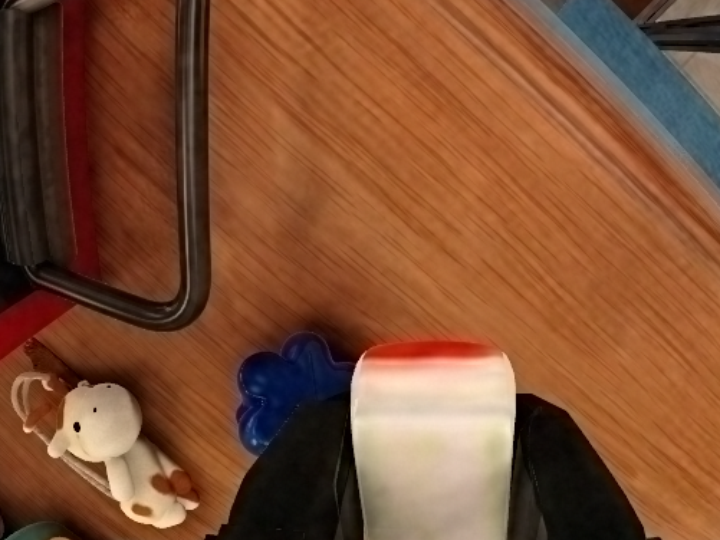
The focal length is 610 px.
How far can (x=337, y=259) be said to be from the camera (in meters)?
0.183

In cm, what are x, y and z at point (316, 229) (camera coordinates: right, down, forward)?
(-1.3, -1.2, 18.1)

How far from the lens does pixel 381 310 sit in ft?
0.611

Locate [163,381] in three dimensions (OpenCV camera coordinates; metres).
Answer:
(-0.073, 0.041, 0.215)

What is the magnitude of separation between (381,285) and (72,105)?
11.3 cm

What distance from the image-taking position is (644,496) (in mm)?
194

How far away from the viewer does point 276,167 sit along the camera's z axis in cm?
17.7

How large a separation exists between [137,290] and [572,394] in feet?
0.491

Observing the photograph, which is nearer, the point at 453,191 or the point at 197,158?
the point at 197,158

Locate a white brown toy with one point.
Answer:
[157, 493]

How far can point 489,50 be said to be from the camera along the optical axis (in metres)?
0.153

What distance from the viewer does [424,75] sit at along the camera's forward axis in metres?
0.159

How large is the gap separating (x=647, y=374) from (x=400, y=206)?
9.5cm

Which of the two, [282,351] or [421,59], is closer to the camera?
[421,59]

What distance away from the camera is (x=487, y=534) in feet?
0.324

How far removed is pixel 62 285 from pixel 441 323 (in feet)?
0.365

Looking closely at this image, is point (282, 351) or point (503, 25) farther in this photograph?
point (282, 351)

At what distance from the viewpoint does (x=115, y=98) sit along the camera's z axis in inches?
7.08
